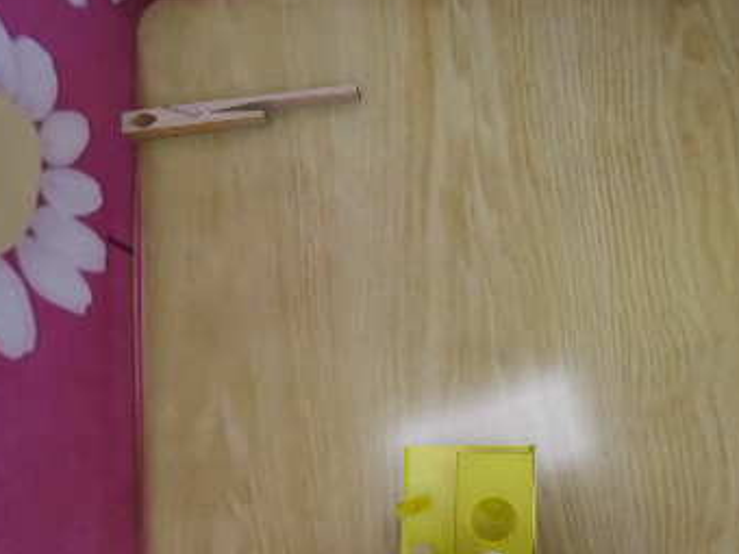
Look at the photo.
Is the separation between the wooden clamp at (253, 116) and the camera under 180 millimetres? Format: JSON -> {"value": false}
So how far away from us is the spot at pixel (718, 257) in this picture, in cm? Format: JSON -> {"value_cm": 34.3}
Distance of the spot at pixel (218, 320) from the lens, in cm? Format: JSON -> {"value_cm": 40.8}
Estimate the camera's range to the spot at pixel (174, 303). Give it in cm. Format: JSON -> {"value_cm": 41.8}
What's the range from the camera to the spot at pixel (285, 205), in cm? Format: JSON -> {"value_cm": 42.3}
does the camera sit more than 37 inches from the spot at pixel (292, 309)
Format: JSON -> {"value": false}
